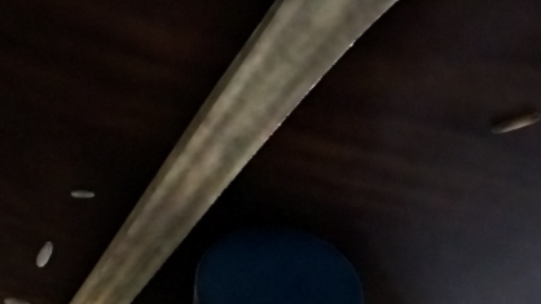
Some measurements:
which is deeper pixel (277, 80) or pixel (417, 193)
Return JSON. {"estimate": "pixel (417, 193)"}
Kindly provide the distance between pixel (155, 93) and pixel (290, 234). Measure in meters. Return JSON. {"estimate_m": 0.04}
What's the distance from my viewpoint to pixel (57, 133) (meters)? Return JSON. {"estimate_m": 0.12}
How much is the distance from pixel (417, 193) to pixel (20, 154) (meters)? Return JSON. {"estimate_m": 0.07}
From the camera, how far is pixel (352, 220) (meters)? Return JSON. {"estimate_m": 0.15}
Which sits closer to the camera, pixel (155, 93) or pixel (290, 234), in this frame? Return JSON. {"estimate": "pixel (155, 93)"}
